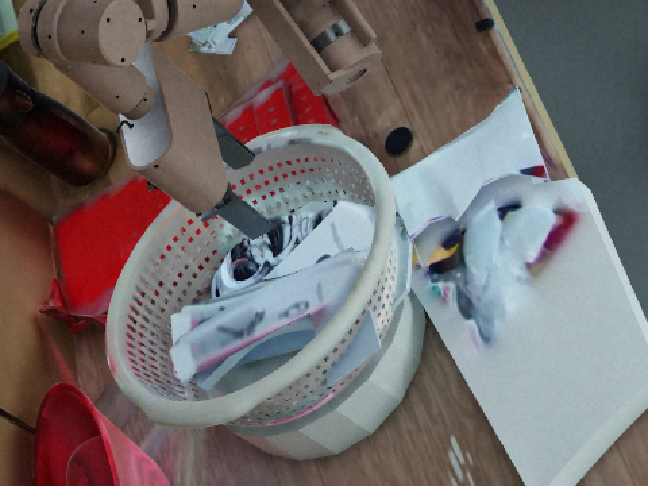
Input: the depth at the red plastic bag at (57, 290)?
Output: 2.83 m
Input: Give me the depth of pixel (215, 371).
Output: 2.56 m
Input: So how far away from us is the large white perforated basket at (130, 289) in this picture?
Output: 2.66 m
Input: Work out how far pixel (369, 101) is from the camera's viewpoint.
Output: 2.75 m
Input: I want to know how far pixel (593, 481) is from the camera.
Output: 2.40 m
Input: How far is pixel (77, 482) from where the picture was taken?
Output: 2.61 m
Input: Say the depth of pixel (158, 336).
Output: 2.65 m
